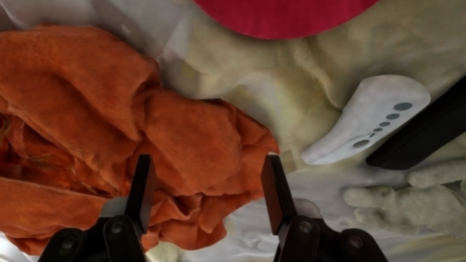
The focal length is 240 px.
How far the fingers are from the white teddy bear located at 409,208?

37.4 centimeters

How far do I need to slide sideways to line up with the black bar located at 442,129?

right 25.5 centimeters

Does the ray from the fingers go within 4 centimeters of the spot at 269,104? Write 1 for yes and 0 for no.

0

By how much, and which way, is the white remote located at 347,136 off to the side of the gripper?

right 13.8 centimeters

distance gripper fingertips→the spot at 31,211?

23.8 centimeters

Give the along-axis distance from the fingertip plane to the white remote located at 347,136.

7.2 centimeters

If the hand keeps moving straight where it points, how far until the fingertips are level with the black bar located at 442,129?

9.6 centimeters

